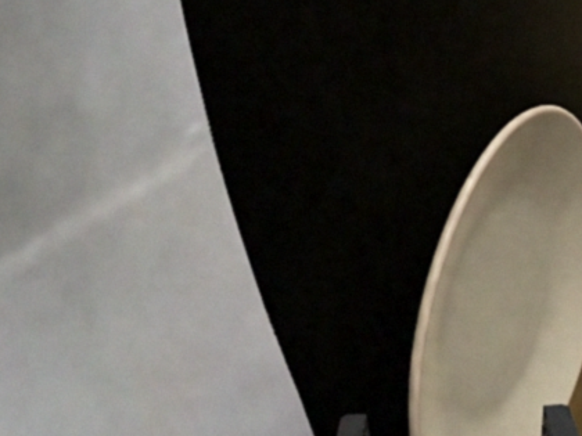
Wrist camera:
<question>Quick one: the surface at (498,7) nearer the lens than the surface at (275,35)?</question>
<answer>No</answer>
<question>What's the range from the camera to the plate seen at (520,198)? Reply in plain English.</question>
<answer>Roughly 23.4 cm from the viewpoint.</answer>
<question>Is it the surface at (229,420) or the surface at (471,213) that's farther from the camera? Reply in plain English.</question>
<answer>Looks like the surface at (471,213).</answer>
<question>So how far away from us is the surface at (301,183) in this picture? Reply in plain English.</question>
<answer>Depth: 15.7 cm.</answer>
